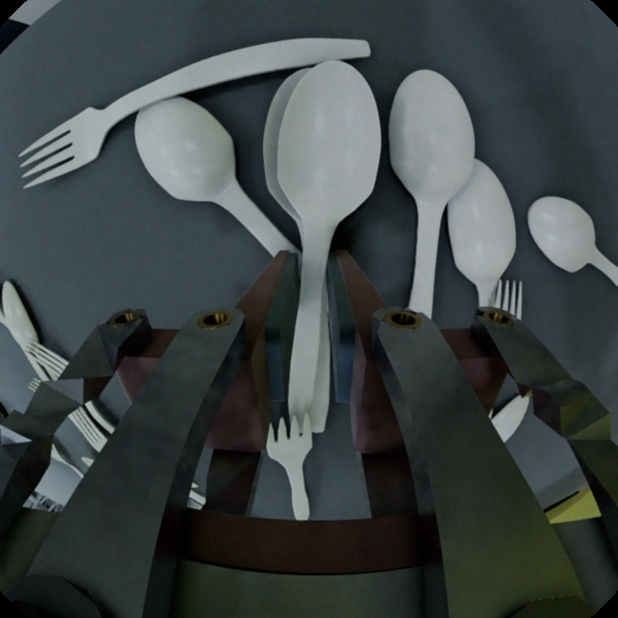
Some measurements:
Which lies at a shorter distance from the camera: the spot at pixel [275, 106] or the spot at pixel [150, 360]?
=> spot at pixel [150, 360]
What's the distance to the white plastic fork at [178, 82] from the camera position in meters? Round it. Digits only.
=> 0.08
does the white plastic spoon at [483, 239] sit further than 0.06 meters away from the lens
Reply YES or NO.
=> YES
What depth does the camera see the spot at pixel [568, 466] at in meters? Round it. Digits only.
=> 0.20
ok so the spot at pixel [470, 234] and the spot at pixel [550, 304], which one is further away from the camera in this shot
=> spot at pixel [550, 304]
